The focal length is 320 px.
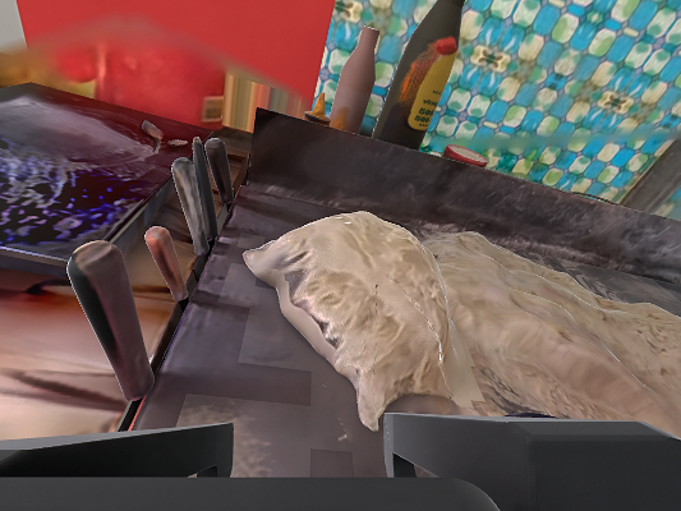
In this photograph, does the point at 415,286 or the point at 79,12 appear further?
the point at 79,12

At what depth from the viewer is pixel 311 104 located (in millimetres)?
608

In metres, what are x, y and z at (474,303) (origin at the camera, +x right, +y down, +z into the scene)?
(0.164, 0.059, 0.403)

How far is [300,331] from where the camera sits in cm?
31.6

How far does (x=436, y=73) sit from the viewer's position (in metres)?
0.446

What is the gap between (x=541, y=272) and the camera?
500mm

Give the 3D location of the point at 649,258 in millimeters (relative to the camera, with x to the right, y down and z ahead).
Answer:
(624, 6, 674)

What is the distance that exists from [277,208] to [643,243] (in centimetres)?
70.5

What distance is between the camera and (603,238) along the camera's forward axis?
0.635 metres

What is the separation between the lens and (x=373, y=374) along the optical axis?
0.289m

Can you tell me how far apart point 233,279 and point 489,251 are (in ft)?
1.279

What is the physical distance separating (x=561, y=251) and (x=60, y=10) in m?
0.967

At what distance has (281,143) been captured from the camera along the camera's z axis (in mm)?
485

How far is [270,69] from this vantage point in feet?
1.867

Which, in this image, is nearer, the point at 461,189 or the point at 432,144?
the point at 461,189

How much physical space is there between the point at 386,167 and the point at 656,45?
1.788 feet

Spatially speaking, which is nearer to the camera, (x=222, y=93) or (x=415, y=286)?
(x=415, y=286)
